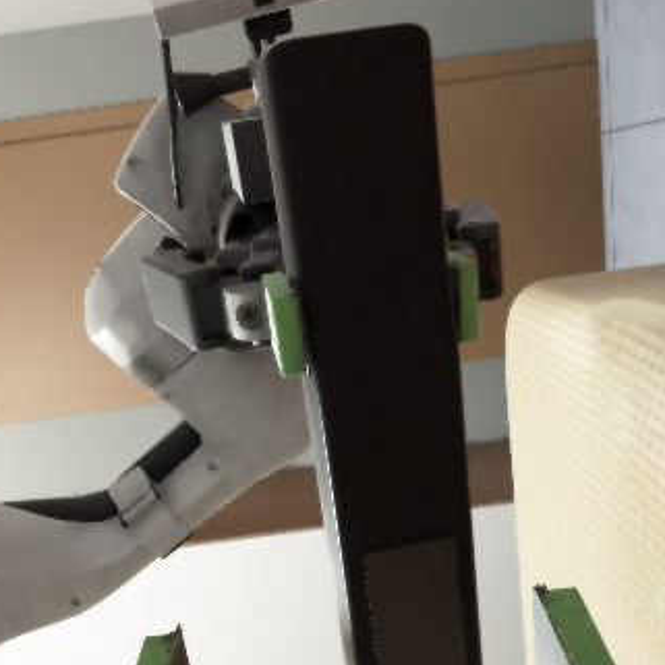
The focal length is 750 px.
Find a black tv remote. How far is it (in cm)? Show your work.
Position in the image: (382, 363)
Endpoints: (306, 402), (461, 380)
Apparent size = √((461 − 306)² + (402 − 380)²) = 157 px
Actual size ≈ 4.5 cm
Depth = focal length × actual size / apparent size = 750 × 4.5 / 157 = 21.5 cm
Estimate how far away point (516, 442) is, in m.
1.21
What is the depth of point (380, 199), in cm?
20.2
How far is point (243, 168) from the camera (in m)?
0.30
